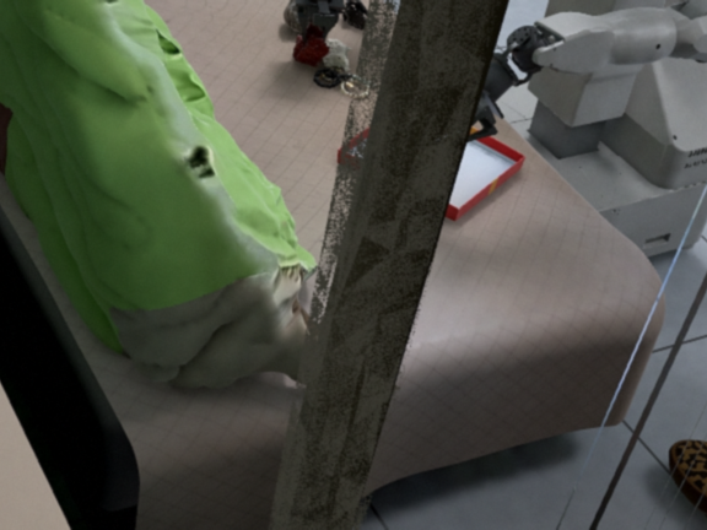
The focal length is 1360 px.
is the camera less than 80 centimetres away from the point at 133,355

no

Would you say the red scrunchie at 309,49 sits under 190 centimetres away from the camera?

no

Estimate depth: the beige blanket at 258,331. Use cm. Reply in plain English.

Approximately 196 centimetres.

Estimate, in the real 3D scene, the distance from the beige blanket at 258,331 to the red scrunchie at 309,49. Use cm. Reply in plain English.

The distance is about 103 centimetres.

How far away from the viewer does the point at 694,329 sit? Use cm. Reply in plain English.

It's roughly 302 centimetres from the lens.

What's the as-the-crow-flies distance from the green quilt at 122,93 to the point at 694,329? Use cm. Reply in plain English.

It comes to 161 centimetres.

Along the optical axis, what's the offset from the green quilt at 122,93 to the point at 594,350? Use cm. Reply in plain English.

It's 51 centimetres deeper.

